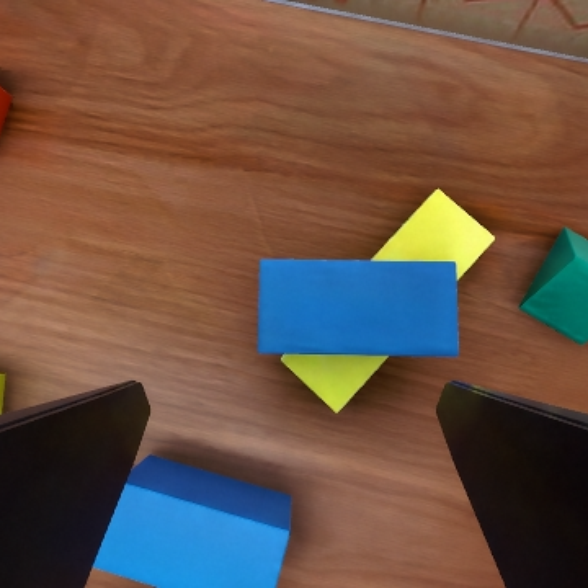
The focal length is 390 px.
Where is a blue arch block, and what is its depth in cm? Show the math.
Pixel: (383, 311)
Endpoints: (258, 305), (457, 309)
Apparent span = √((457 − 258)² + (309 − 305)²) = 199 px
Actual span ≈ 6.0 cm
Distance = focal length × actual span / apparent span = 390 × 6.0 / 199 = 11.8 cm
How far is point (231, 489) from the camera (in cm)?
14.4
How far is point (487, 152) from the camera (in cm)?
16.6
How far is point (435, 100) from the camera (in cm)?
16.8
